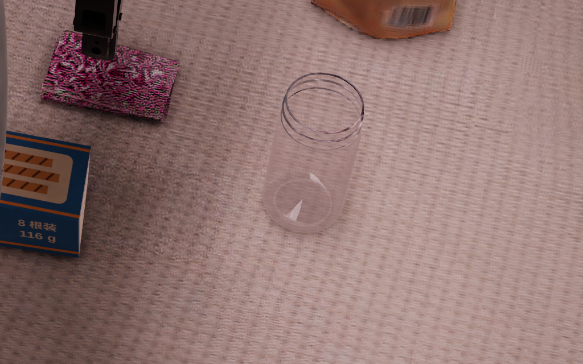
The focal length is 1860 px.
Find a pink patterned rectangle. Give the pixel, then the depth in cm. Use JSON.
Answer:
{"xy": [98, 83], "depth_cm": 131.7}

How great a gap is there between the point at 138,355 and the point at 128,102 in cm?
20.7

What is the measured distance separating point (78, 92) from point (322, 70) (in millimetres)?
181

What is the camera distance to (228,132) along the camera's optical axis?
4.312 feet

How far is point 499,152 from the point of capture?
4.383 ft

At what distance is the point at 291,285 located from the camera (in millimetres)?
1240

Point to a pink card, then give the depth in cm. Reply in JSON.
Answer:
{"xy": [93, 106], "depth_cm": 130.7}

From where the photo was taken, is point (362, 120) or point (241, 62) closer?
point (362, 120)

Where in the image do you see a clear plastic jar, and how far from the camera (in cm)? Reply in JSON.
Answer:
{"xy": [318, 185], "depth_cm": 122.1}

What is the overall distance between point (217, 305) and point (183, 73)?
0.202 meters

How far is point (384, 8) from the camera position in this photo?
4.460 feet

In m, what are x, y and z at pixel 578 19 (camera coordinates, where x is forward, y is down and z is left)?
(1.430, -0.125, -0.220)

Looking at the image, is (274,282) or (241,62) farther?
(241,62)

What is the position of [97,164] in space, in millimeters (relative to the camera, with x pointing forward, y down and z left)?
(1281, -12, 134)

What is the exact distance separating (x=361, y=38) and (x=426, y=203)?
15.6cm

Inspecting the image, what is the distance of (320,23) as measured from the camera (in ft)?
4.565

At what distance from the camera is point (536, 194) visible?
1.316 metres

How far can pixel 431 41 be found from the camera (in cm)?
139.5

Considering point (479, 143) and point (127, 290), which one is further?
point (479, 143)

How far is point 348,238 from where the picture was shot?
1.271 meters
